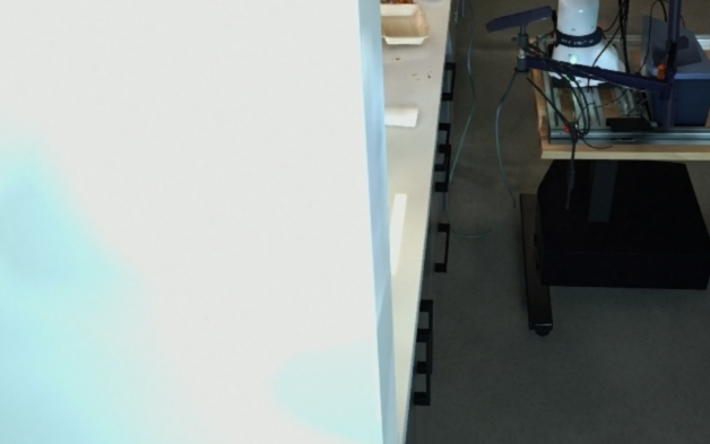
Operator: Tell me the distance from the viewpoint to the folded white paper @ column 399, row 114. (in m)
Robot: 2.35 metres
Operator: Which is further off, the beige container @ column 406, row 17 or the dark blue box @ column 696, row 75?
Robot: the beige container
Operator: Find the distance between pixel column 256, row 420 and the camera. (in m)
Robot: 1.25 metres
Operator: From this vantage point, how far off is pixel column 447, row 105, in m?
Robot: 3.02 metres
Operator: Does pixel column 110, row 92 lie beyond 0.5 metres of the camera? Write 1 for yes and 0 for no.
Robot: 1
